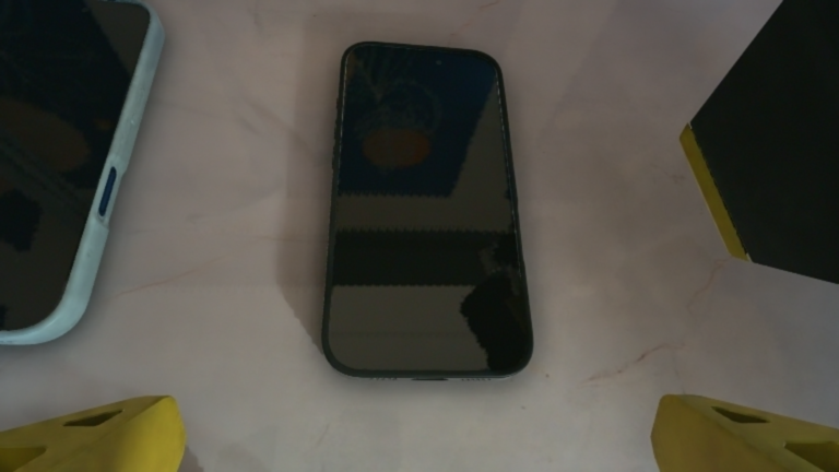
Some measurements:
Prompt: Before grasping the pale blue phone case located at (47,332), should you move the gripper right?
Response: nope

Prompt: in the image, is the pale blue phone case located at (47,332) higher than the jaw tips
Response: yep

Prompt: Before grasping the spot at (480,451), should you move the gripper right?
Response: yep

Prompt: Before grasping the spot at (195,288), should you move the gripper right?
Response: nope

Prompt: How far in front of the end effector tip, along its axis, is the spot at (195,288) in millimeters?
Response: 70mm

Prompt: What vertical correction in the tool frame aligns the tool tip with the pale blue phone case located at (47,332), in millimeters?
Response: down: 15mm

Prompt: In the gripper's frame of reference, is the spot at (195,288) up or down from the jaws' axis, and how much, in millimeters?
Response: down: 12mm

